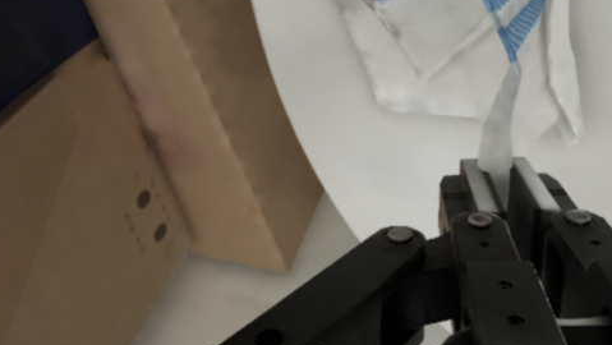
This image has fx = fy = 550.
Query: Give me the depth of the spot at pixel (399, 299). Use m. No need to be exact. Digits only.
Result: 0.12
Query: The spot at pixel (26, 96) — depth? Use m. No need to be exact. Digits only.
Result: 0.56
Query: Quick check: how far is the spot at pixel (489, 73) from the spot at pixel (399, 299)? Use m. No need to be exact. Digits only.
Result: 0.19
